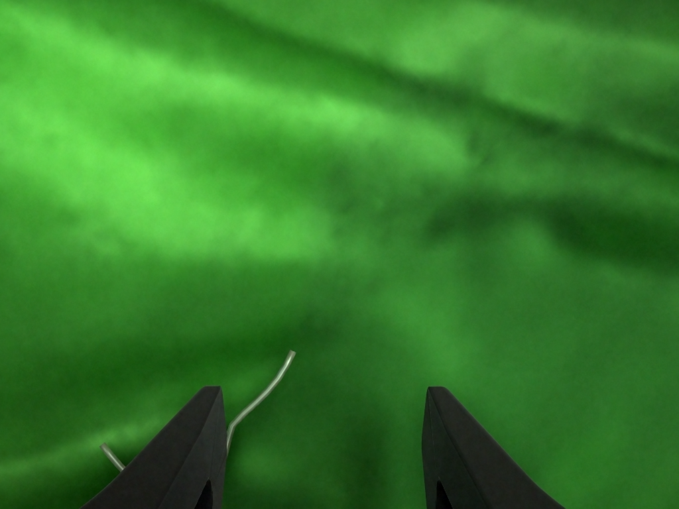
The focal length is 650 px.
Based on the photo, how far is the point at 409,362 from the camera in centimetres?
13.5

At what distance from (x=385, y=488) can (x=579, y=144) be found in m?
0.083

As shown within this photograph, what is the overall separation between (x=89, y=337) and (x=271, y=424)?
0.135 feet

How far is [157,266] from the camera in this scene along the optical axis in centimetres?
13.4

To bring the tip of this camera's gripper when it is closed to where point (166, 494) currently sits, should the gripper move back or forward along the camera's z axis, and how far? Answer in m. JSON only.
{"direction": "back", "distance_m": 0.037}

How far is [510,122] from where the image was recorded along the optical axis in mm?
139

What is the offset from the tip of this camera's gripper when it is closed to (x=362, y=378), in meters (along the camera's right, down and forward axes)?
(0.007, -0.001, 0.024)

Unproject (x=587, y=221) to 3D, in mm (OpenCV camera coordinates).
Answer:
(53, -7, 139)

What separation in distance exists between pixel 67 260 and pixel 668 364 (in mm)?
128

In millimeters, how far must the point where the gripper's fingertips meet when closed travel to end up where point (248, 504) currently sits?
36

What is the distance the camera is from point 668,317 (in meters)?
0.139

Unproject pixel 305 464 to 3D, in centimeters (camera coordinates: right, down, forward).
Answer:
(-0.7, 4.3, 13.3)

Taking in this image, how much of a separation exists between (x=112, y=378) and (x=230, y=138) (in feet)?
0.180

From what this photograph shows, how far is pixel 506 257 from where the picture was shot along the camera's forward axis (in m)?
0.137

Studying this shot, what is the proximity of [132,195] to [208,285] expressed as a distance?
0.025 metres

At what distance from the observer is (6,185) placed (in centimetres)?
13.4

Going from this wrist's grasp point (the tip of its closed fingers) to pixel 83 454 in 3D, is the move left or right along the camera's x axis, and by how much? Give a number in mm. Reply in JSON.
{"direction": "left", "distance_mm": 49}

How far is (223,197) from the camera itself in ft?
0.444

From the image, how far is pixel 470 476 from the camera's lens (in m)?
0.078

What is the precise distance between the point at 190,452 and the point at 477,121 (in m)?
0.091

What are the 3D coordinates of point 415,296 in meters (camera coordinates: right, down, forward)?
(0.016, 0.009, 0.136)

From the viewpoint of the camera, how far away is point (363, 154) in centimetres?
13.7
